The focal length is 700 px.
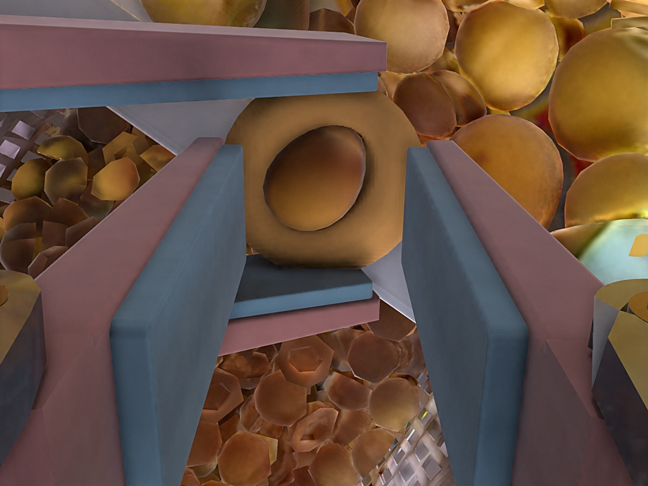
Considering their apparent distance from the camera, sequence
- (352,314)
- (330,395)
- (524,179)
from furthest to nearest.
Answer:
1. (330,395)
2. (524,179)
3. (352,314)

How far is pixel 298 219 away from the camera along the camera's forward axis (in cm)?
12.2

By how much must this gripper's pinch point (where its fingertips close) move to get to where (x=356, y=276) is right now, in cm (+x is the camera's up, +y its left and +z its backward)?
(-1.1, -0.6, -1.5)

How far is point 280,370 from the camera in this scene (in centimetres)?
44.6

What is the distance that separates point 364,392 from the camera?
0.461 metres

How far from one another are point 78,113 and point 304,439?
0.256 meters

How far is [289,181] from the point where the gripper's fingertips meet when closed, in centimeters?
1.2

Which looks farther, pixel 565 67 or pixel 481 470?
pixel 565 67

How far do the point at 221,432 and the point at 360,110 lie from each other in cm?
39.0

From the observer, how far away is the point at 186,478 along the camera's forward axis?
0.414 m

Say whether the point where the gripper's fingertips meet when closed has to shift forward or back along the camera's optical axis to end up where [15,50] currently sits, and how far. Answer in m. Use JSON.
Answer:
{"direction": "back", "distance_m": 0.017}

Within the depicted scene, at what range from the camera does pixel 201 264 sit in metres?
0.073

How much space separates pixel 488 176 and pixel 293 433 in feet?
1.238

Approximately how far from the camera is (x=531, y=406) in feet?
0.167

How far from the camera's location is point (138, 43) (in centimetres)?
9.5

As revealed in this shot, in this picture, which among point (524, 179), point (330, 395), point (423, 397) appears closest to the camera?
point (524, 179)

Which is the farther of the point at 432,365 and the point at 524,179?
the point at 524,179

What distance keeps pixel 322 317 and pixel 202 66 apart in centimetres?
4.6

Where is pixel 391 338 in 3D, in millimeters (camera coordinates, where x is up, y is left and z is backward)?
(-62, -44, -454)

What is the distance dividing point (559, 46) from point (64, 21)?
14.9 centimetres

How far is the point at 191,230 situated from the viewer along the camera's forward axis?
0.232ft

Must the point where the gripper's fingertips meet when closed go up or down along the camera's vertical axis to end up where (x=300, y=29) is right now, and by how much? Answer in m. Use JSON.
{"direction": "up", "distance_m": 0.055}

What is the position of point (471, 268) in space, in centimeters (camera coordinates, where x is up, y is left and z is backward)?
(-0.2, -1.3, -6.2)

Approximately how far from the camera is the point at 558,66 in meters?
0.195

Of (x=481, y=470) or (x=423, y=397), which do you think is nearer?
(x=481, y=470)

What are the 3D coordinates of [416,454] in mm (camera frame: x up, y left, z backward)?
(-137, -60, -452)

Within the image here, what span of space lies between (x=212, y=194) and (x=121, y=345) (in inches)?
1.30
